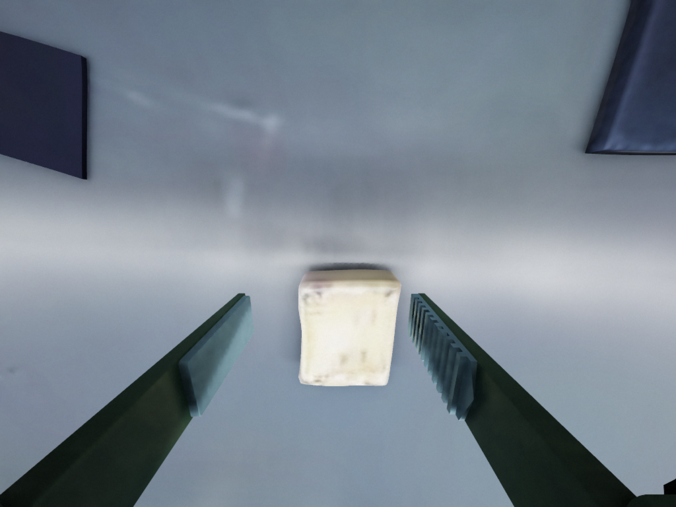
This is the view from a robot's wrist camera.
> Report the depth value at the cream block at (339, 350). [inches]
6.2 in
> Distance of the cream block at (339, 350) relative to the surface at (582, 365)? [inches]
9.2 in
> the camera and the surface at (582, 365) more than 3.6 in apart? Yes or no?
yes
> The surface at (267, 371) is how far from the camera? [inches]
7.6 in
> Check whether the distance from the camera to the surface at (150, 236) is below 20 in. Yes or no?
yes
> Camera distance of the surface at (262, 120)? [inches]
5.5 in
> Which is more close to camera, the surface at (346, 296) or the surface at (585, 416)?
the surface at (346, 296)
